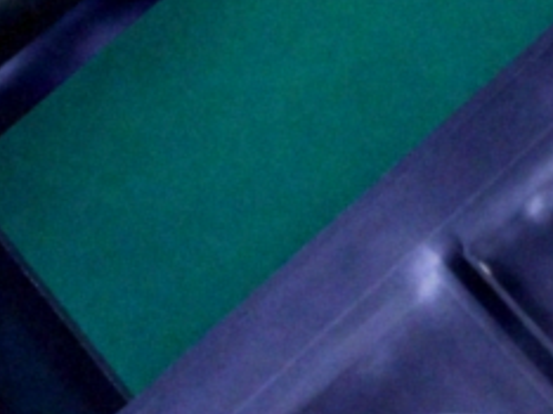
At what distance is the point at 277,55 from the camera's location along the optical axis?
0.204 metres

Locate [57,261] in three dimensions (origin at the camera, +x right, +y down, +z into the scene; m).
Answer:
(-0.040, 0.010, 0.205)

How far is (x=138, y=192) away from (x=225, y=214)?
1.7 cm

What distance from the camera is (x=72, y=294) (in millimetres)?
203

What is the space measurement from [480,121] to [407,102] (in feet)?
0.125

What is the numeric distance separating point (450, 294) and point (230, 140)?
0.057 metres

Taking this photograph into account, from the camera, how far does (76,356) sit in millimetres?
295

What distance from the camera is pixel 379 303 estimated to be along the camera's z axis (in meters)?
0.155

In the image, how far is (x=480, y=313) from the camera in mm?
157

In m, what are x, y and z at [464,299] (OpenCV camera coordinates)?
(0.028, 0.014, 0.160)

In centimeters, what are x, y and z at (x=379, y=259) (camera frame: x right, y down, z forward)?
(1.5, 0.8, 16.1)

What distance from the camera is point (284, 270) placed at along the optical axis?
7.00 inches

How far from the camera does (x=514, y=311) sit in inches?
6.05

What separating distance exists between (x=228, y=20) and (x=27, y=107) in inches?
1.65

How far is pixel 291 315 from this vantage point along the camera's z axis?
162 millimetres

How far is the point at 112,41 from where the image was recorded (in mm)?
209

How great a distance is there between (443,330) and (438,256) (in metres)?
0.017
